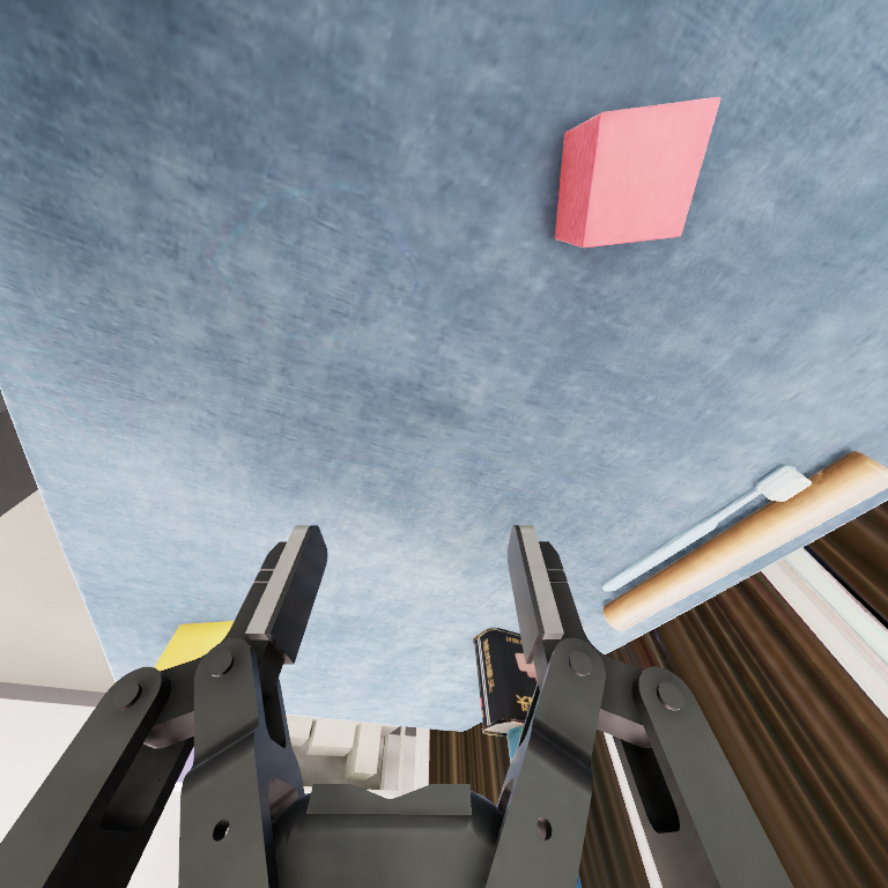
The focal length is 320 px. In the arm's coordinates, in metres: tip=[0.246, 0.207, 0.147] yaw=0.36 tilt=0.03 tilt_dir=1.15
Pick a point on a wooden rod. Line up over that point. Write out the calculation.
Wooden rod: at (645, 600)
Going straight down, the gripper lands at: (424, 410)
Offset right in the image ~ 0.200 m
Offset up in the image ~ -0.196 m
Image right, in the arm's axes = (cos(yaw), sin(yaw)) = (cos(0.36), sin(0.36)) = (0.936, 0.352)
Image up, in the arm's axes = (-sin(yaw), cos(yaw)) = (-0.352, 0.936)
Move = offset right * image right + offset up * image up = 0.200 * (0.936, 0.352) + (-0.196) * (-0.352, 0.936) = (0.256, -0.113) m
New position = tip + move = (0.246, 0.207) + (0.256, -0.113) = (0.502, 0.094) m
Distance to move = sqrt(0.256**2 + (-0.113)**2) = 0.280 m
Already lined up (within 0.02 m)? 0.280 >= 0.02, so no
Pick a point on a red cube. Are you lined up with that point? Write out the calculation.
Red cube: at (663, 147)
Going straight down, the gripper lands at: (424, 410)
Offset right in the image ~ 0.079 m
Offset up in the image ~ 0.114 m
Image right, in the arm's axes = (cos(yaw), sin(yaw)) = (cos(0.36), sin(0.36)) = (0.936, 0.352)
Image up, in the arm's axes = (-sin(yaw), cos(yaw)) = (-0.352, 0.936)
Move = offset right * image right + offset up * image up = 0.079 * (0.936, 0.352) + 0.114 * (-0.352, 0.936) = (0.034, 0.135) m
New position = tip + move = (0.246, 0.207) + (0.034, 0.135) = (0.280, 0.342) m
Distance to move = sqrt(0.034**2 + 0.135**2) = 0.139 m
Lined up (within 0.02 m)? 0.139 >= 0.02, so no
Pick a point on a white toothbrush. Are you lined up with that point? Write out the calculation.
White toothbrush: at (776, 487)
Going straight down, the gripper lands at: (424, 410)
Offset right in the image ~ 0.242 m
Offset up in the image ~ -0.057 m
Image right, in the arm's axes = (cos(yaw), sin(yaw)) = (cos(0.36), sin(0.36)) = (0.936, 0.352)
Image up, in the arm's axes = (-sin(yaw), cos(yaw)) = (-0.352, 0.936)
Move = offset right * image right + offset up * image up = 0.242 * (0.936, 0.352) + (-0.057) * (-0.352, 0.936) = (0.247, 0.032) m
New position = tip + move = (0.246, 0.207) + (0.247, 0.032) = (0.493, 0.239) m
Distance to move = sqrt(0.247**2 + 0.032**2) = 0.249 m
Lined up (within 0.02 m)? 0.249 >= 0.02, so no
